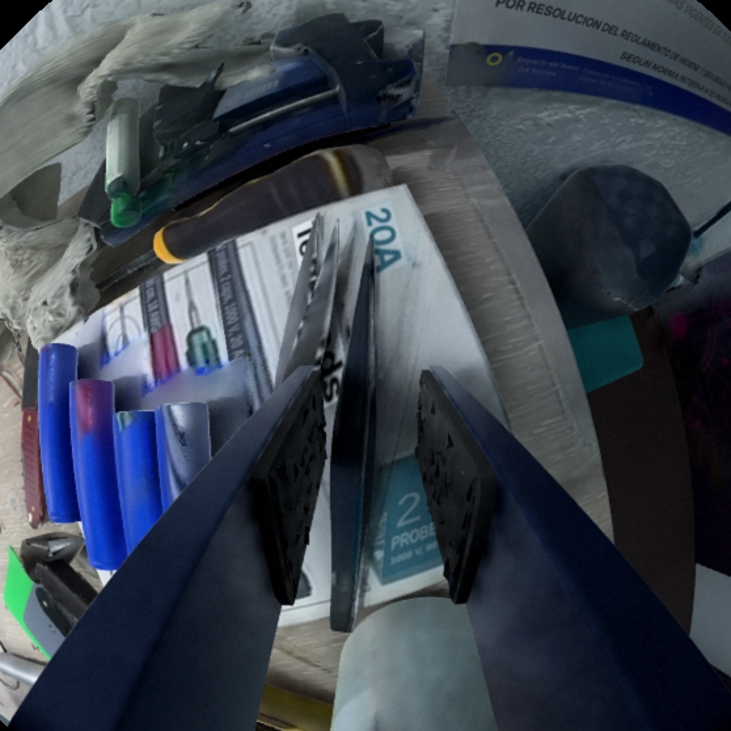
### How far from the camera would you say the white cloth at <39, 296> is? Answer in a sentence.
The z-distance from the camera to the white cloth at <39, 296> is 10.7 cm.

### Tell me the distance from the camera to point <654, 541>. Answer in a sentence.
From the viewpoint of this photo, point <654, 541> is 78.2 cm away.

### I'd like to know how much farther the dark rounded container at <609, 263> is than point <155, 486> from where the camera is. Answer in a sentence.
Along the viewing axis, the dark rounded container at <609, 263> lies beyond point <155, 486> by 14.0 cm.

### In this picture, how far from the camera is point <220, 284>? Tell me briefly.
The distance between the lens and point <220, 284> is 11.0 cm.

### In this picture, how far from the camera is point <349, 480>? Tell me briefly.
The distance from the camera to point <349, 480> is 9.3 cm.

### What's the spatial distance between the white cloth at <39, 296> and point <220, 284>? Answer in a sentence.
The actual distance between the white cloth at <39, 296> and point <220, 284> is close to 10.0 cm.

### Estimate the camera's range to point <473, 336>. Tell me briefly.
By my estimate, point <473, 336> is 10.6 cm from the camera.

